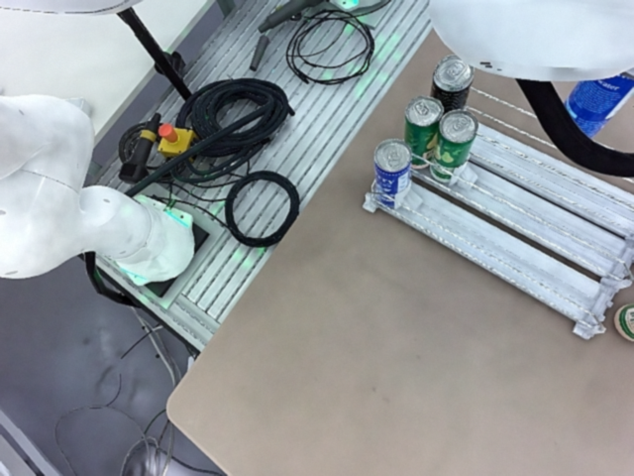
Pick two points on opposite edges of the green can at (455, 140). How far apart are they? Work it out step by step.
Actual span: about 5.1 cm
Edge pixels: (437, 134), (472, 146)
Span in the image = sqrt((472 - 437)^2 + (146 - 134)^2) = 37 px
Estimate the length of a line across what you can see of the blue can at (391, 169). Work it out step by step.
Actual span: about 4.9 cm
Edge pixels: (374, 169), (409, 169)
Span in the image = 409 - 374 = 35 px
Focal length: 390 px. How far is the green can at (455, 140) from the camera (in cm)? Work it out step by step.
Depth = focal length * actual span / span in the image = 390 * 5.1 / 37 = 53.8 cm
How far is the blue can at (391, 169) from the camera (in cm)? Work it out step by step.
Depth = focal length * actual span / span in the image = 390 * 4.9 / 35 = 54.6 cm
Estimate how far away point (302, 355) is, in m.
0.615
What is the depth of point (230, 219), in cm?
85.9
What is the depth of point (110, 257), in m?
0.701
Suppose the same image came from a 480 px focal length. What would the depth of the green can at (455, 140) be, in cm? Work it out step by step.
Depth = focal length * actual span / span in the image = 480 * 5.1 / 37 = 66.2 cm
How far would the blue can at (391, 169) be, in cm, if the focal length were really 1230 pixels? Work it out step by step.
Depth = focal length * actual span / span in the image = 1230 * 4.9 / 35 = 172.2 cm
